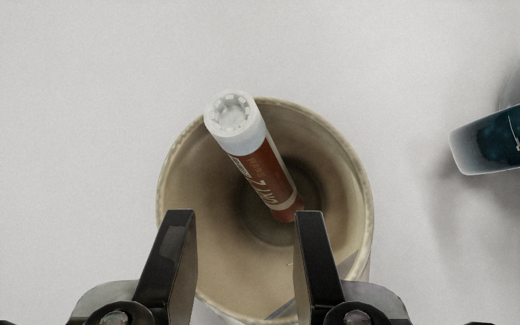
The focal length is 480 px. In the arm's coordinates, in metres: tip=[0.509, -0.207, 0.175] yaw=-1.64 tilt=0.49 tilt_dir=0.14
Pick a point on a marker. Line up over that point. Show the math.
Marker: at (235, 128)
Where the gripper would land: (278, 215)
Offset right in the picture: about -0.007 m
Offset up in the picture: about 0.034 m
Picture right, in the arm's axes = (cos(yaw), sin(yaw)) = (cos(-1.64), sin(-1.64)) = (-0.069, -0.998)
Picture up, in the arm's axes = (-sin(yaw), cos(yaw)) = (0.998, -0.069)
Move = offset right * picture right + offset up * picture up = -0.007 * (-0.069, -0.998) + 0.034 * (0.998, -0.069) = (0.034, 0.005) m
New position = tip + move = (0.509, -0.207) + (0.034, 0.005) = (0.543, -0.202) m
Length of the move = sqrt(0.034^2 + 0.005^2) = 0.034 m
Lined up before the move (within 0.02 m)? 0.034 >= 0.02, so no
